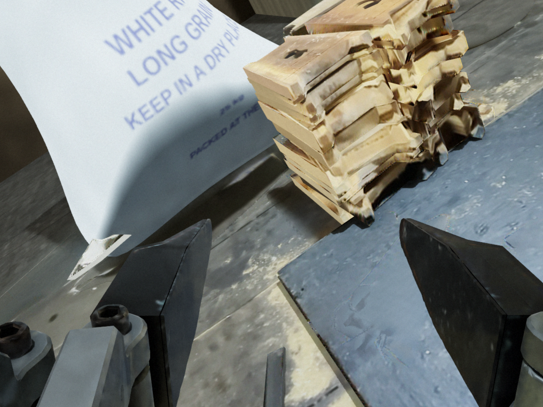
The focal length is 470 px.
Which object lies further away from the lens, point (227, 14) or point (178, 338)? point (227, 14)
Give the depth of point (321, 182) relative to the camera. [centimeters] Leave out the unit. 57.6
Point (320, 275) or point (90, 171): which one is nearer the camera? point (320, 275)
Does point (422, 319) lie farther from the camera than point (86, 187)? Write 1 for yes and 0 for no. 0
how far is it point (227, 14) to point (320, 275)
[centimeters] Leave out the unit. 160.7
